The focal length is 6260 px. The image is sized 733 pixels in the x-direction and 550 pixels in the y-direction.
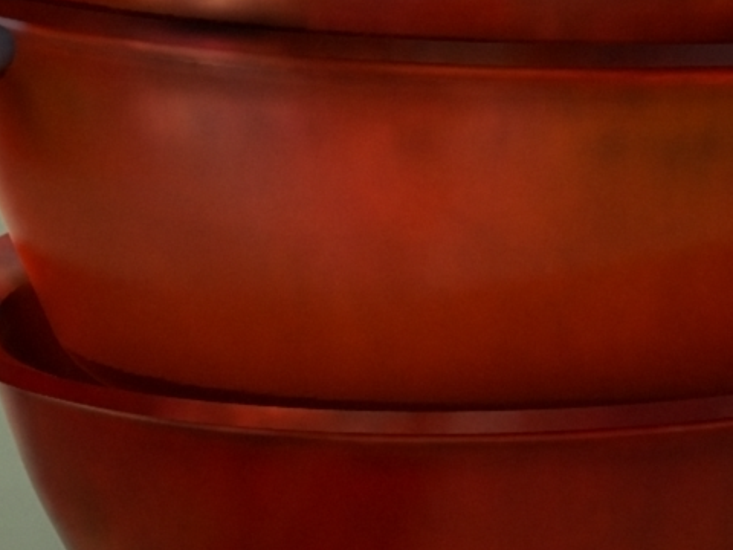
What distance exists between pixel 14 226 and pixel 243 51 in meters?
0.068

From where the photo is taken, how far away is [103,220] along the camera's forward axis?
757 mm

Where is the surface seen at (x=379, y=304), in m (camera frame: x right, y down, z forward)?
(0.002, 0.004, 0.743)

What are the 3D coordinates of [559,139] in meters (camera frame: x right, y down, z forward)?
(0.023, -0.016, 0.730)

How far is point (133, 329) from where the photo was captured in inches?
30.13

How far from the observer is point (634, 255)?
739 millimetres

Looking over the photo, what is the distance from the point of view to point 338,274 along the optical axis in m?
0.742

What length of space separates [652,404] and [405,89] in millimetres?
47

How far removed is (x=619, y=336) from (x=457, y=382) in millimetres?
20

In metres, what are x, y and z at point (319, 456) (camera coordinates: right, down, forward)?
(-0.006, 0.022, 0.747)

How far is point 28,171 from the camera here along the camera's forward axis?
2.512ft

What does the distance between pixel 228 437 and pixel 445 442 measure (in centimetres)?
2.8

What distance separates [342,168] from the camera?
2.408ft

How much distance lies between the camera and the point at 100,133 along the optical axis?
750mm

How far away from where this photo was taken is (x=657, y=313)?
0.745 m

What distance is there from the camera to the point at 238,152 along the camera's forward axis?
73.8cm

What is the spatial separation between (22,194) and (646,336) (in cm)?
8.1
